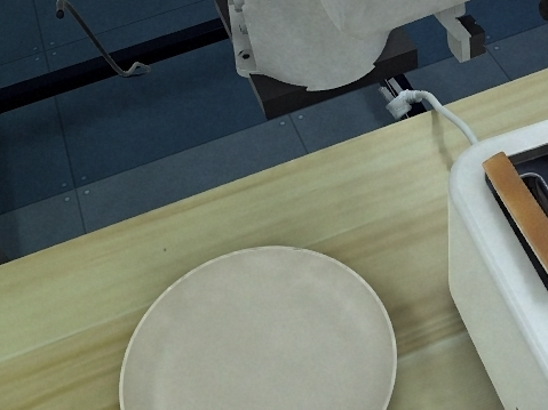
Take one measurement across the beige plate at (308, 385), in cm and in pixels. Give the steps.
Actual span ≈ 21.9 cm
Opposite edges: (124, 352), (396, 352)
Span in the image = 396 − 124 = 272 px
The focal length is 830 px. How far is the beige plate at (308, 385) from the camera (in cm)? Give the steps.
Depth = focal length × actual span ÷ span in the image = 830 × 21.9 ÷ 272 = 66.8 cm
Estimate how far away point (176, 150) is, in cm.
180.6
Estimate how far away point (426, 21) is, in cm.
199.5
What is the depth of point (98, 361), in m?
0.693
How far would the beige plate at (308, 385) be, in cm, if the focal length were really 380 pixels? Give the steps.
Depth = focal length × actual span ÷ span in the image = 380 × 21.9 ÷ 272 = 30.6 cm
